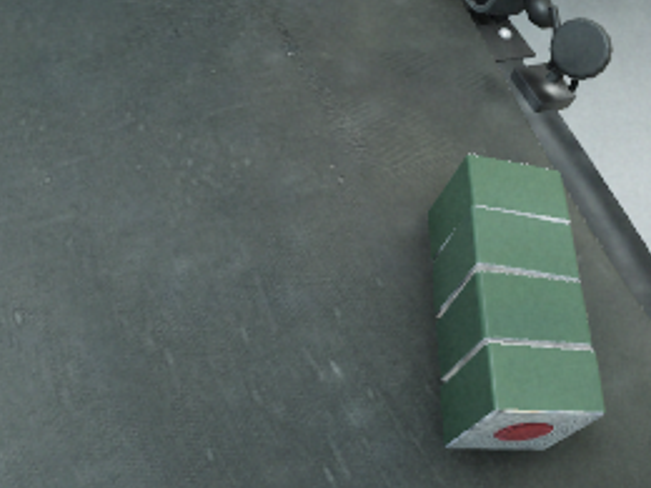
1. Could you tell me the width of the green sushi roll block at (517,384)? (in millimetres)
51 mm
2. Determine the distance from the green sushi roll block at (517,384) to the green sushi slice at (469,319). (in millimetres)
26 mm
3. From the camera, how far is the green sushi roll block at (517,384)? (in millimetres)
202 mm
